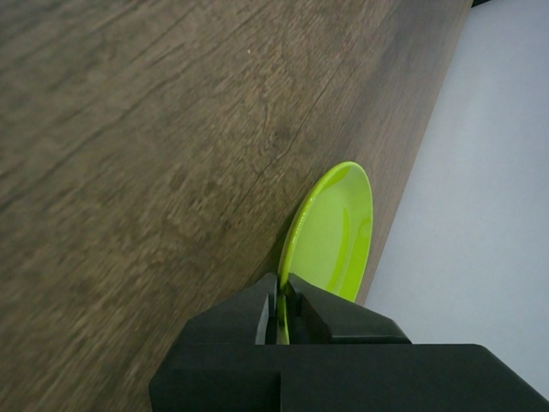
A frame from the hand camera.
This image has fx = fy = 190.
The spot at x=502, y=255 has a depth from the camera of 28 centimetres.
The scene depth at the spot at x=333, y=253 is 18 centimetres.
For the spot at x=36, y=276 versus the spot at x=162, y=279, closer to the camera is the spot at x=36, y=276.
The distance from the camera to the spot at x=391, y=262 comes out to 35 centimetres.
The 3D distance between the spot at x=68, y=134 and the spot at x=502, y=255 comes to 47 centimetres.
